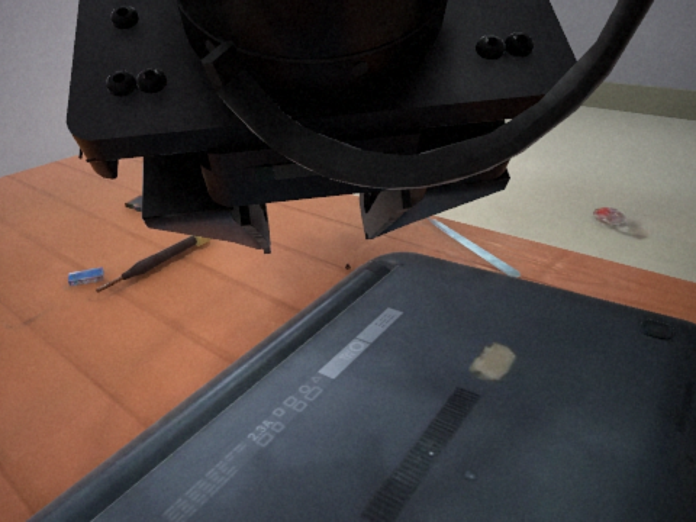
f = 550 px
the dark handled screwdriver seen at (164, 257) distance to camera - 408 millimeters
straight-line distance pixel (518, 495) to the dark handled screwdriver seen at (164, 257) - 302 millimeters
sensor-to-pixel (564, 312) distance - 289 millimeters
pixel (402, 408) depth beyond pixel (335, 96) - 126 millimeters
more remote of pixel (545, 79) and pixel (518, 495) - Pixel (518, 495)
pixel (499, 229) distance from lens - 1446 millimeters
